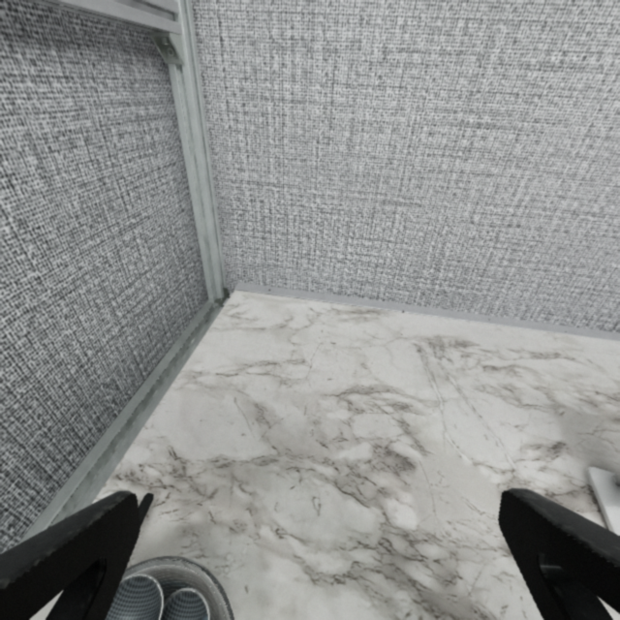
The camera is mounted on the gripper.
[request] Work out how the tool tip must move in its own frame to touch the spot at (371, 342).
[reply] 3.7 inches to the right, 3.0 inches down and 15.5 inches forward
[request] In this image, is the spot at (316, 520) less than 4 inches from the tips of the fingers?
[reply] No
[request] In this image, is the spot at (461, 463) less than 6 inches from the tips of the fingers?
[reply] No
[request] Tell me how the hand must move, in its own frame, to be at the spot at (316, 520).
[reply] 0.1 inches to the right, 7.0 inches down and 6.6 inches forward
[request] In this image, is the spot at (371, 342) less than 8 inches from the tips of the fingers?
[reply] No
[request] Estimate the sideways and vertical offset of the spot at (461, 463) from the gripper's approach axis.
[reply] 6.4 inches to the right and 6.3 inches down
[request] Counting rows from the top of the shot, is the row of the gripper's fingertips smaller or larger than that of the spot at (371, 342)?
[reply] Larger
